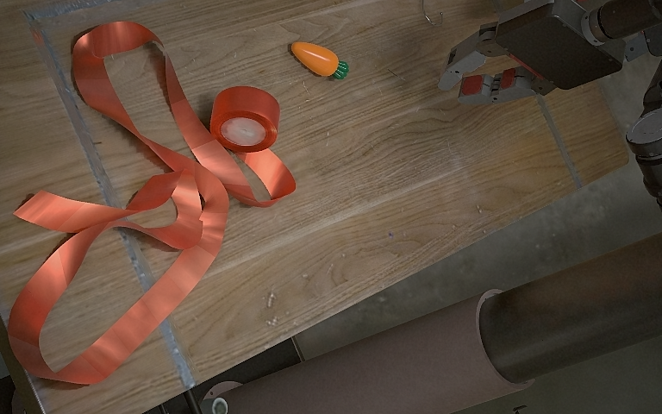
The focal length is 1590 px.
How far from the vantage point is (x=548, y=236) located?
2.96m

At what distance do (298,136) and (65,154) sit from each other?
16.65 inches

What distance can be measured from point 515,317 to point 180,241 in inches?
24.76

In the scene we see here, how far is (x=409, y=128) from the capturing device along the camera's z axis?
233.6 centimetres

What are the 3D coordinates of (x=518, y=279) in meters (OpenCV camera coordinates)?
(0.356, 0.138, 3.012)

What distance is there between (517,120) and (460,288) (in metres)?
0.59

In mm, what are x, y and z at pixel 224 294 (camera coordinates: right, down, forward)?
(-128, 106, 1914)

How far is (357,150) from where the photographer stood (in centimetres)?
221.8

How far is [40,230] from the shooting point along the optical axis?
68.10 inches

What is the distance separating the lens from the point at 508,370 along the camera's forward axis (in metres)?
2.33

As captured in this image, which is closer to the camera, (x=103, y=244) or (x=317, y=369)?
(x=103, y=244)

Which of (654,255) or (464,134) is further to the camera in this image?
(464,134)

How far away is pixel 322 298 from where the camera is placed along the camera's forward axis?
80.72 inches

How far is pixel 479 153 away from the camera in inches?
96.72

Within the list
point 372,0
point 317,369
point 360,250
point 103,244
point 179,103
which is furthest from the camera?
point 317,369

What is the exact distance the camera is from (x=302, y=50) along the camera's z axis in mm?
2166

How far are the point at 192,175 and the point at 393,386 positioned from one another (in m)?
0.66
